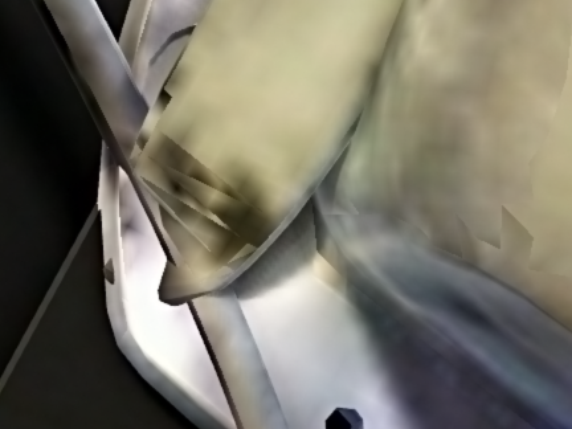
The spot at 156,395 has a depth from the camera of 0.54 metres.
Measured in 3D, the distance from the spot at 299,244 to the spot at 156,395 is 0.02 metres.
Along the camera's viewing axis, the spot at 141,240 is 0.53 metres out.
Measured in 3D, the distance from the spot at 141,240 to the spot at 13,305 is 0.03 metres.
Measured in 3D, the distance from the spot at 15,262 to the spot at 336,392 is 0.05 metres.
